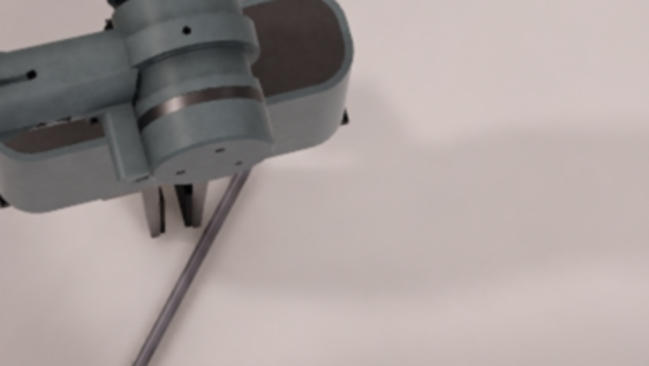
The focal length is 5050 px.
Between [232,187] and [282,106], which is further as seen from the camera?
[232,187]

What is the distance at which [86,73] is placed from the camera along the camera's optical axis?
6.465ft

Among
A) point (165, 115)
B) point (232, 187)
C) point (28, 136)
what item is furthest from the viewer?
point (232, 187)

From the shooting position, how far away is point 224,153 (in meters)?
1.970

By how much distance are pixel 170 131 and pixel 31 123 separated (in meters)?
0.058

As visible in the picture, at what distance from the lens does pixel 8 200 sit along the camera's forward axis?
2.185m

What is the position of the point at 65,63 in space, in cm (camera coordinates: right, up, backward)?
(-10.1, 4.6, -197.1)

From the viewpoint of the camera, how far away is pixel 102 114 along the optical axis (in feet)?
6.489

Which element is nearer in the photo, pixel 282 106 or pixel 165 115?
pixel 165 115

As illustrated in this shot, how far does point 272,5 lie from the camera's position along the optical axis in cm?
213.7

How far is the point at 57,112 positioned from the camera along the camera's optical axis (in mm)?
1974

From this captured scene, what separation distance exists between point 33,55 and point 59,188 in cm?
19.5

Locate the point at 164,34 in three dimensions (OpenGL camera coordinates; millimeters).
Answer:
(-62, 58, -1964)

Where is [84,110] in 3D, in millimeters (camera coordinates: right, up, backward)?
(-94, 28, -1977)

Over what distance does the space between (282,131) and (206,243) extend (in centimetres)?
13.8

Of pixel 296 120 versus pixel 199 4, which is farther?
pixel 296 120

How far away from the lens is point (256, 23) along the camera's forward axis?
2.135 metres

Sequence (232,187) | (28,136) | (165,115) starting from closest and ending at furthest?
1. (165,115)
2. (28,136)
3. (232,187)

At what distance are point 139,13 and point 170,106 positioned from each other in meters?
0.040

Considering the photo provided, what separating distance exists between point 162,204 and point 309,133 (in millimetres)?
104

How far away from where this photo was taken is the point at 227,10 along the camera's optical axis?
1.978m

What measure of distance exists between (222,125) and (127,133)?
0.139ft

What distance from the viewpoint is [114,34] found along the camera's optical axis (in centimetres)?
197.9
